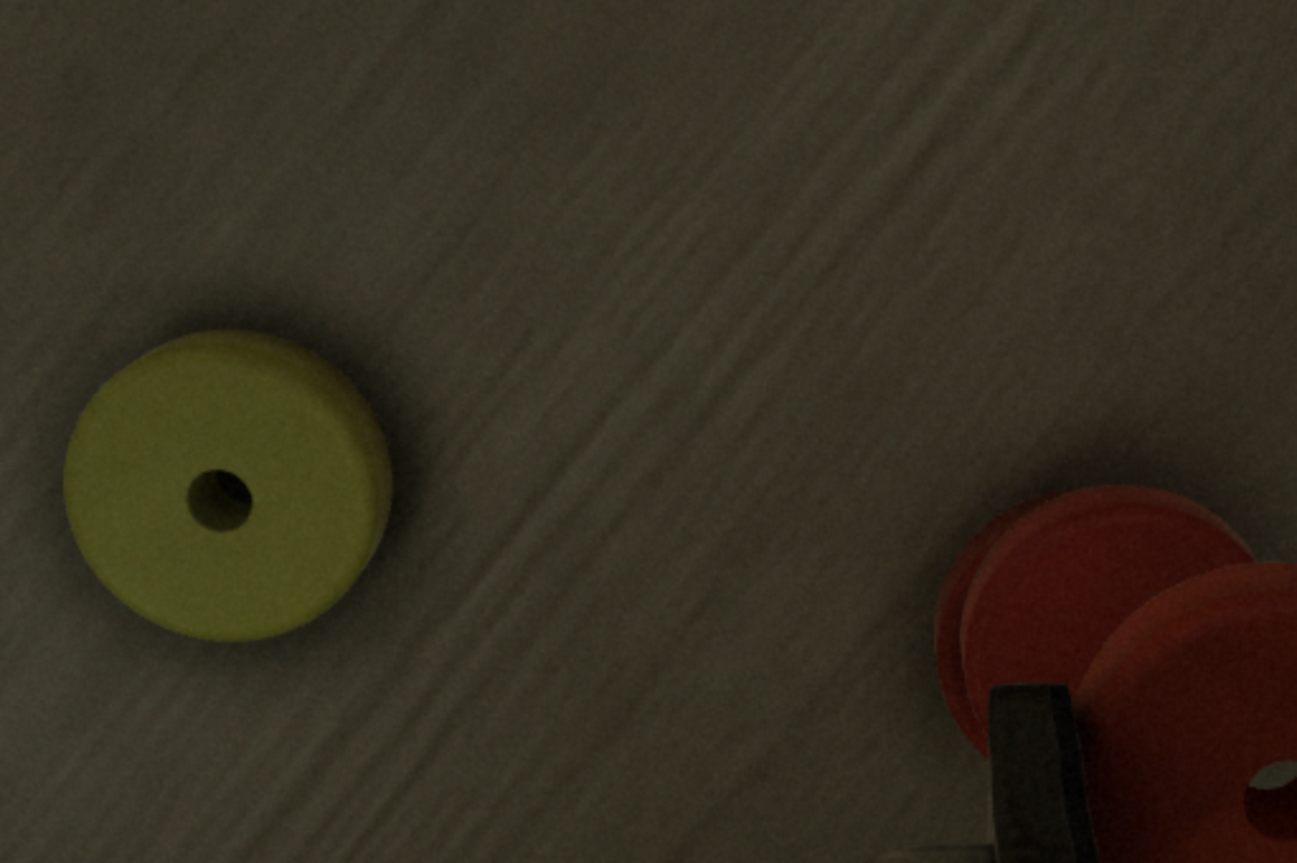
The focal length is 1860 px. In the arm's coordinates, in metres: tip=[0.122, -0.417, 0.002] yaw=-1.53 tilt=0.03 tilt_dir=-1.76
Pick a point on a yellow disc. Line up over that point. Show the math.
Yellow disc: pixel (123, 453)
Going straight down, the gripper lands at: (1181, 607)
Offset right in the picture ~ -0.120 m
Offset up in the picture ~ 0.015 m
Picture right, in the arm's axes = (cos(yaw), sin(yaw)) = (cos(-1.53), sin(-1.53)) = (0.041, -0.999)
Picture up, in the arm's axes = (-sin(yaw), cos(yaw)) = (0.999, 0.041)
Move = offset right * picture right + offset up * picture up = -0.120 * (0.041, -0.999) + 0.015 * (0.999, 0.041) = (0.010, 0.120) m
New position = tip + move = (0.122, -0.417) + (0.010, 0.120) = (0.132, -0.297) m
Length of the move = sqrt(0.010**2 + 0.120**2) = 0.120 m
Lined up to begin with (within 0.02 m)? 0.120 >= 0.02, so no
